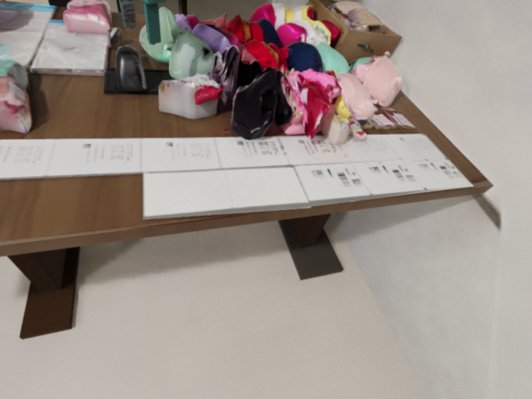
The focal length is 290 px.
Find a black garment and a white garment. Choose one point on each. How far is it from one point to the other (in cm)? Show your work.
Black garment: at (262, 101), depth ≈ 63.1 cm
White garment: at (211, 89), depth ≈ 64.2 cm
Gap across the image ≈ 11.5 cm
Depth gap = 64.2 - 63.1 = 1.1 cm
Total distance = sqrt(gap across the image^2 + depth gap^2) = sqrt(11.5^2 + 1.1^2) = 11.6 cm
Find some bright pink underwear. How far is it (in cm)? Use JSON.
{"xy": [327, 83], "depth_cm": 66.8}
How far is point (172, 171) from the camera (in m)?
0.563
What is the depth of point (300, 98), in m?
0.686
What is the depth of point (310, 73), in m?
0.714
